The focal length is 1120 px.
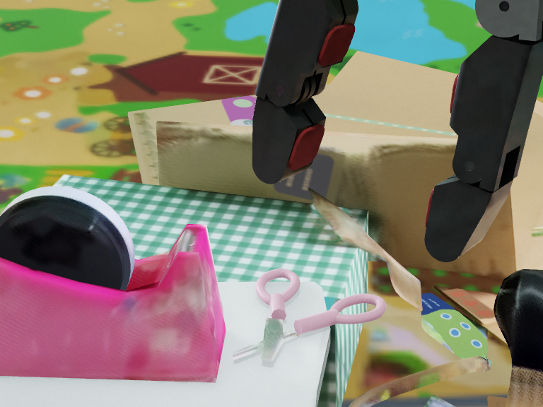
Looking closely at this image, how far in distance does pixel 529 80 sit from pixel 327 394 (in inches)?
16.09

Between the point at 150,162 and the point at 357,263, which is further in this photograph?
the point at 150,162

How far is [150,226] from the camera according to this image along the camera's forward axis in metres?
1.070

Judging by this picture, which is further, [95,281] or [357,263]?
[357,263]

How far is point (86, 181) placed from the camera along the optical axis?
1159mm

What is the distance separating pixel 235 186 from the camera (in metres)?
1.147

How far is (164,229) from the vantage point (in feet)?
3.493

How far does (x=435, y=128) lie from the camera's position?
1.556 metres

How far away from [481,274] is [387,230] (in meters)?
0.114

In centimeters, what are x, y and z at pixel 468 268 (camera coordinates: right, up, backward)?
(20.6, -6.8, -116.5)

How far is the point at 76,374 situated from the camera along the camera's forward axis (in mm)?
671

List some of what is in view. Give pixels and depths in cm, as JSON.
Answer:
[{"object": "pink scissors", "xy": [274, 343], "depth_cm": 69.6}, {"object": "pink tape dispenser", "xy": [105, 326], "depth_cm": 65.8}, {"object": "green packet", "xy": [470, 338], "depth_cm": 108.4}, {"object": "twisted tape scrap", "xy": [342, 231], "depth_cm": 103.0}]

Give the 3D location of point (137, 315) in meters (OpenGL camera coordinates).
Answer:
(-0.079, -0.066, -0.654)

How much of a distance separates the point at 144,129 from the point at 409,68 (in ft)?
1.523

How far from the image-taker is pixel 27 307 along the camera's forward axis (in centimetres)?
65.8

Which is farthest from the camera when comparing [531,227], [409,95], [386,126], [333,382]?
[409,95]

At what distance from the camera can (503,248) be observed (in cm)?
111.8

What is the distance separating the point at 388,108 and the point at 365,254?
56.6 centimetres
